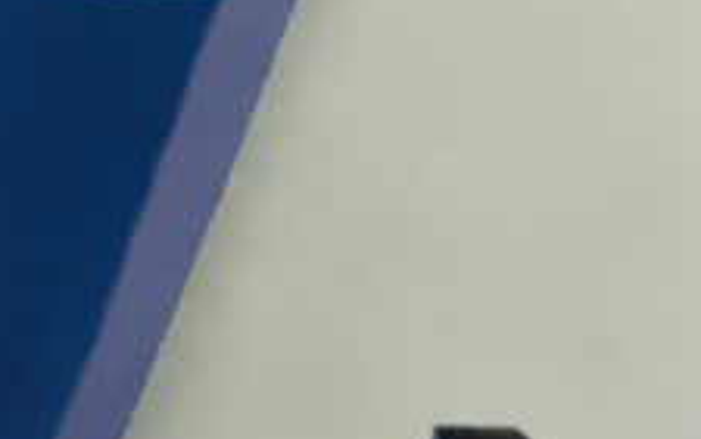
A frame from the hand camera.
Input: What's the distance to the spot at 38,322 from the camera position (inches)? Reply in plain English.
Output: In this image, the depth of the spot at 38,322 is roughly 6.4in.
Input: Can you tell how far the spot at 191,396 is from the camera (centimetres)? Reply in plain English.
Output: The distance between the lens and the spot at 191,396 is 18.0cm.
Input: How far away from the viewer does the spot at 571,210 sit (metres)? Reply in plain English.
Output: From where the picture was taken, the spot at 571,210 is about 0.174m away.
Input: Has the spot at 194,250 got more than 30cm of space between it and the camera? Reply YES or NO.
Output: NO
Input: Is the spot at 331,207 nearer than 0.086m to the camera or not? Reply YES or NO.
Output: NO
